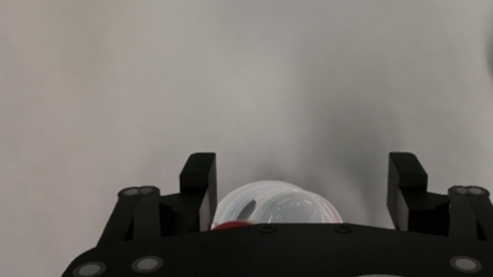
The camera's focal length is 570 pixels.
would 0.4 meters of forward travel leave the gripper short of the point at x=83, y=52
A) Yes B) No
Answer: B
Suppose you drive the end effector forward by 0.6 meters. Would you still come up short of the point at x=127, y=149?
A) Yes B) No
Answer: B
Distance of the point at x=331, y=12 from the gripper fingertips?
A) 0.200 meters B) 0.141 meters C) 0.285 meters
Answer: C
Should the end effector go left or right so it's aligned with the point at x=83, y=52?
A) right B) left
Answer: B
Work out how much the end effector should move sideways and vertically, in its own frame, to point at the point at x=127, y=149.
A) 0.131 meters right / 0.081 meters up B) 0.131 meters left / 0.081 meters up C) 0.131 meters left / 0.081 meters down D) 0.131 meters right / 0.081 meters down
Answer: C
